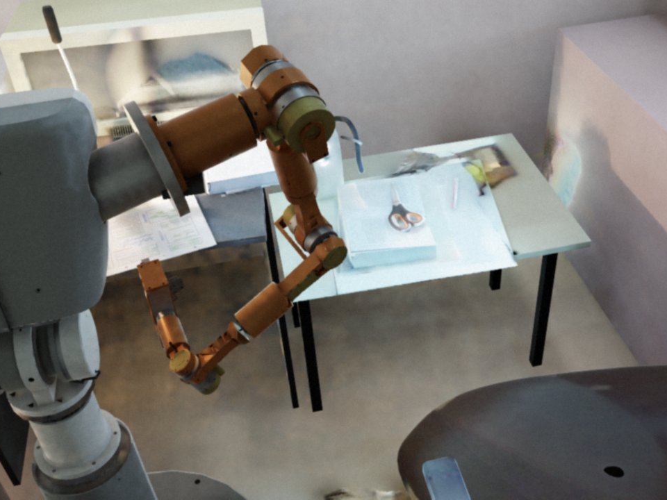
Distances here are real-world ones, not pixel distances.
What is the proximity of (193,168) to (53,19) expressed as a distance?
3.114ft

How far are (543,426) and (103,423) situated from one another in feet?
3.082

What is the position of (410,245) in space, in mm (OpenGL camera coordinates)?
(183, 11, -1822)

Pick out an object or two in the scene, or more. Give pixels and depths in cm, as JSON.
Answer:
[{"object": "punch machine", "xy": [48, 11], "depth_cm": 175.9}, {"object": "pale blue booklet", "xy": [374, 231], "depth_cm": 187.0}]

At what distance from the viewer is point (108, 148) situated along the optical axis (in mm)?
1016

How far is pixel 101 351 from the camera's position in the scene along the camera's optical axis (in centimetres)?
254.3

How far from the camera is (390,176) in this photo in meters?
2.146

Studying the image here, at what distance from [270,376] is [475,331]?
676 mm

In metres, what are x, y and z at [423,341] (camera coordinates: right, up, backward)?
(0.291, -0.295, -2.467)

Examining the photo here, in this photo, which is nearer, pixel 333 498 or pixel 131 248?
pixel 131 248

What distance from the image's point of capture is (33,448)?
2254 millimetres

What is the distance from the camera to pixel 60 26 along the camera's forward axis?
1946mm

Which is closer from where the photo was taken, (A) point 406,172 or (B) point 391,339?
(A) point 406,172

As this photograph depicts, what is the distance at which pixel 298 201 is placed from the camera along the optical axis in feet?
4.372

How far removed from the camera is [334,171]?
6.710 feet

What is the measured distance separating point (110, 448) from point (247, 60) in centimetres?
65.2

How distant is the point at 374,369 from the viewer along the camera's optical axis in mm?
2390

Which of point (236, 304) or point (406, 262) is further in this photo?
point (236, 304)
